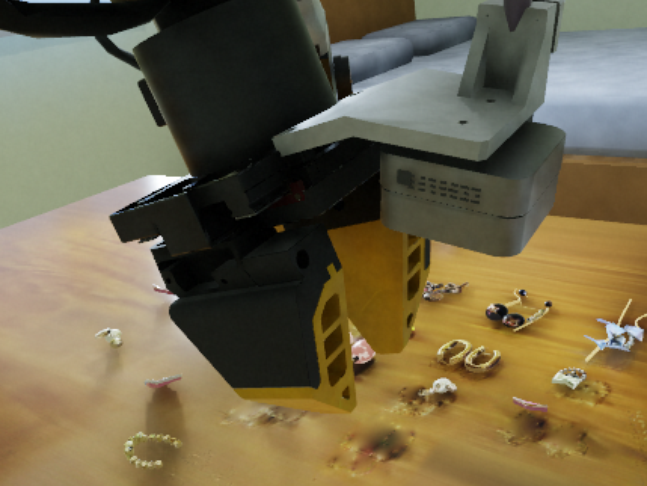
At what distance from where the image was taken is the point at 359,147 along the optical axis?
0.223 metres

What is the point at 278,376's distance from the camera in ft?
0.710

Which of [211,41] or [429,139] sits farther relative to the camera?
[211,41]

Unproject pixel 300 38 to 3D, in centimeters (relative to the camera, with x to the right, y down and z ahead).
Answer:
(-0.7, -6.5, 21.6)

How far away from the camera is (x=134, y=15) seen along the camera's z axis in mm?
190

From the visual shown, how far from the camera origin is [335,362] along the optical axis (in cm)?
23.2

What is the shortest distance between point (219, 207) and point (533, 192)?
0.306 ft

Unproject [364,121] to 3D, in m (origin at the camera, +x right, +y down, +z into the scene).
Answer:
(0.011, -0.032, 0.176)

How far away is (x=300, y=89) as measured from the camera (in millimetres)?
212

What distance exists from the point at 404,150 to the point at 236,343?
0.283 feet

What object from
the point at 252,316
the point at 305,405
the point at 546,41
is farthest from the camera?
the point at 305,405

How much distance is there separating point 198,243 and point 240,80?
0.051 metres

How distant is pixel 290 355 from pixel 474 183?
8.0 cm

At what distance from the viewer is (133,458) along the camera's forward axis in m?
0.327

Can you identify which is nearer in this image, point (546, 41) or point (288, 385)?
point (546, 41)

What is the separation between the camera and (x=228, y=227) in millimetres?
209

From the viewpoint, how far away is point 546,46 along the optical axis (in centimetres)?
18.6

